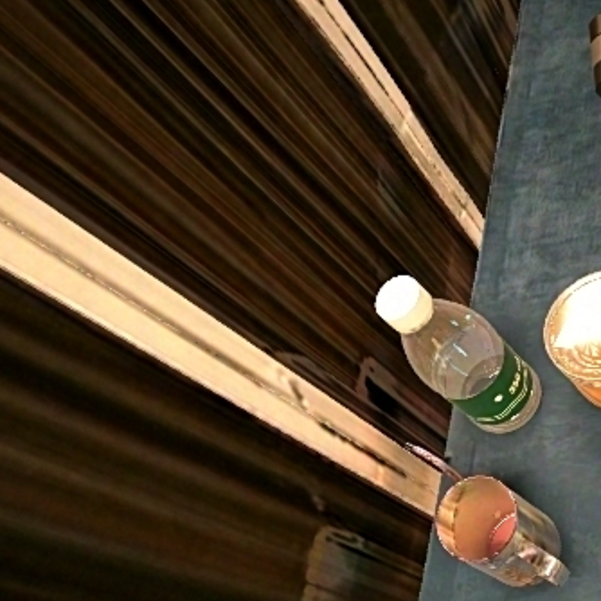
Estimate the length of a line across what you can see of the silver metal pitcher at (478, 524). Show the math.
True size ≈ 5.8 cm
Opposite edges: (461, 559), (501, 482)
Size in pixels = √((501 - 461)² + (559 - 482)²) = 87 px
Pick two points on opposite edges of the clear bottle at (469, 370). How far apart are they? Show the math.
True size ≈ 5.7 cm
Opposite edges: (443, 397), (502, 339)
Size in pixels = √((502 - 443)² + (397 - 339)²) = 83 px
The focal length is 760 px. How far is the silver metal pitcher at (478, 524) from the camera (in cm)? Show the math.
Distance = focal length × true size / size in pixels = 760 × 5.8 / 87 = 50.7 cm
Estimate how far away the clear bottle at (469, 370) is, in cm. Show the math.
Distance = focal length × true size / size in pixels = 760 × 5.7 / 83 = 52.2 cm
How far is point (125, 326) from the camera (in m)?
0.471
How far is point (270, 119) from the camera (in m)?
0.740
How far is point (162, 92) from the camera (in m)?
0.600
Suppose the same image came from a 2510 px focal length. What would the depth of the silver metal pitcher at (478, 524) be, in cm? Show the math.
Distance = focal length × true size / size in pixels = 2510 × 5.8 / 87 = 167.3 cm
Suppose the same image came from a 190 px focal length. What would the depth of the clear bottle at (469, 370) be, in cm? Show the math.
Distance = focal length × true size / size in pixels = 190 × 5.7 / 83 = 13.0 cm
